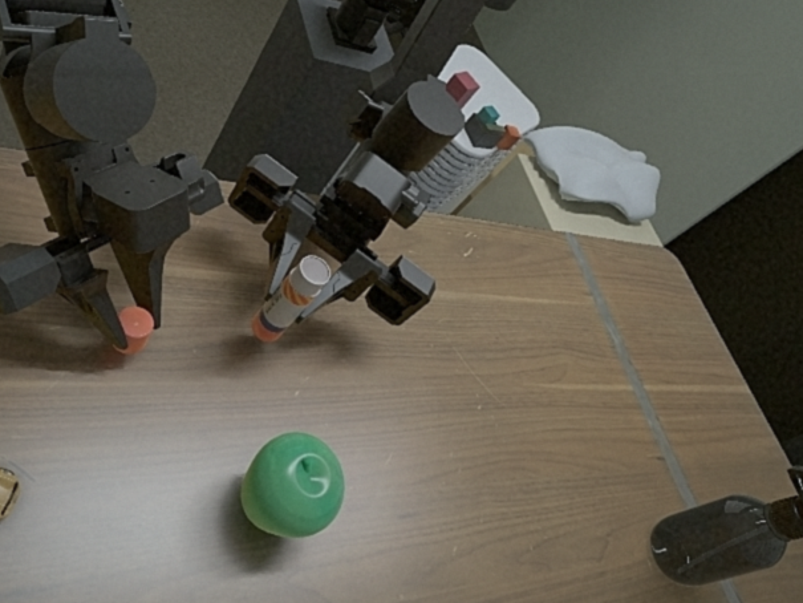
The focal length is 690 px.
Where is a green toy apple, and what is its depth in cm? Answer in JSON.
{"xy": [283, 506], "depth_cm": 45.7}
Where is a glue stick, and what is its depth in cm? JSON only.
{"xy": [293, 298], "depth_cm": 51.8}
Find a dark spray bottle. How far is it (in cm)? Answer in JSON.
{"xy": [705, 554], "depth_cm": 61.7}
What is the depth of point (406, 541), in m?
0.558
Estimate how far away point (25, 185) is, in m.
0.584
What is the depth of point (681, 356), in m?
0.877
